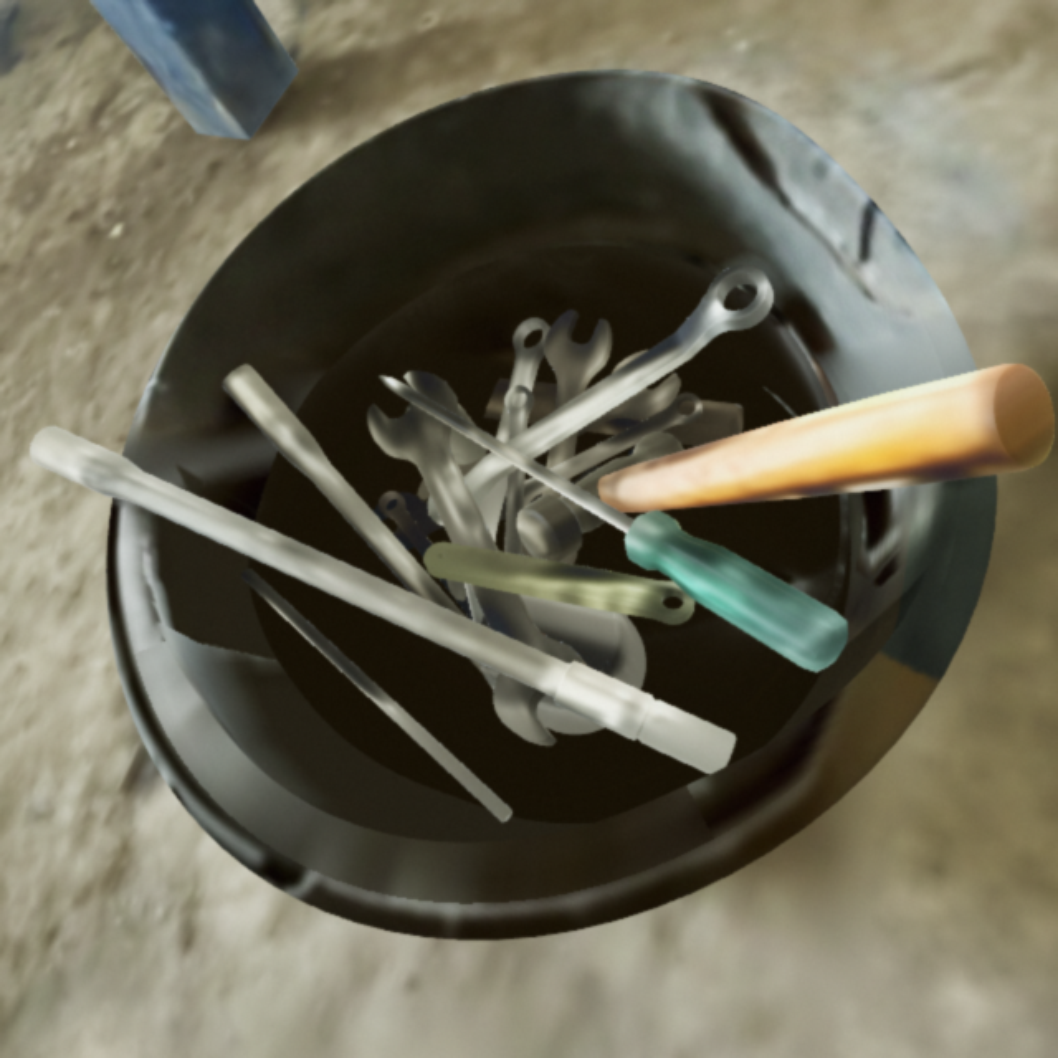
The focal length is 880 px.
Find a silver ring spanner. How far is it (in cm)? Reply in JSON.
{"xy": [710, 306], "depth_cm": 37.3}
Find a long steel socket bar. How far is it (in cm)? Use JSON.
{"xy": [511, 658], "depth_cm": 32.1}
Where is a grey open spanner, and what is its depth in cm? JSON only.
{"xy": [587, 359], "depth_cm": 43.1}
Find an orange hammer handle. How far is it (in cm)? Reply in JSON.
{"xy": [891, 428], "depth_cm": 24.7}
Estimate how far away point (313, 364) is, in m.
0.439
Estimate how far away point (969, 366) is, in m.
0.268
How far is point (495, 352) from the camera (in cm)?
47.9
